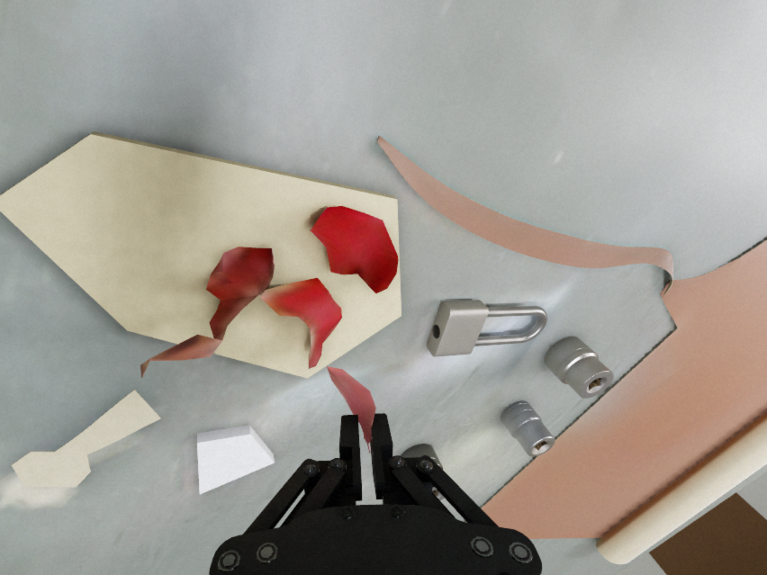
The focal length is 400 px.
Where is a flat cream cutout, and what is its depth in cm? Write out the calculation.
Location: (58, 466)
Edges: (24, 486), (152, 409)
Size in the image = √((152 - 24)² + (486 - 409)²) = 149 px
Physical size ≈ 11.4 cm
Distance from the camera = focal length × physical size / size in the image = 400 × 11.4 / 149 = 30.6 cm
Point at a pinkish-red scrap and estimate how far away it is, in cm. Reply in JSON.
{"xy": [348, 390], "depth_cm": 17.2}
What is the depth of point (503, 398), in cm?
40.8
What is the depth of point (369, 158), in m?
0.227
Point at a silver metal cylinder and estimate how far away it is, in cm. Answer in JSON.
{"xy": [527, 427], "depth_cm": 39.5}
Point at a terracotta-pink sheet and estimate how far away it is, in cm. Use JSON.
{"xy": [705, 440], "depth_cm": 64.5}
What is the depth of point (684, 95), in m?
0.263
